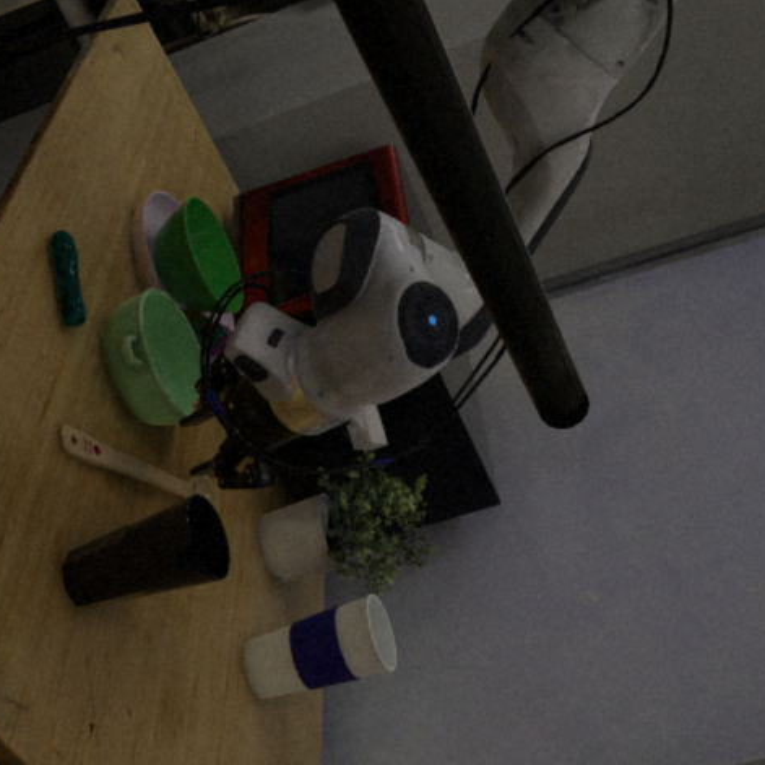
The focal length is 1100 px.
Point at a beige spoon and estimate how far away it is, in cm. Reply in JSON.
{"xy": [109, 458], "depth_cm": 108.3}
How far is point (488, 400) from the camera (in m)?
1.888
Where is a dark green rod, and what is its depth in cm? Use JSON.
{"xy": [69, 309], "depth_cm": 110.1}
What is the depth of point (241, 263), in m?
1.636
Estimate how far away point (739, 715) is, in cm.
131.1
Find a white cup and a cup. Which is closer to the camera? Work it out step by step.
White cup: pixel (328, 640), depth ≈ 122.1 cm
Cup: pixel (148, 546), depth ≈ 92.6 cm
Depths: 92.6 < 122.1
Answer: cup
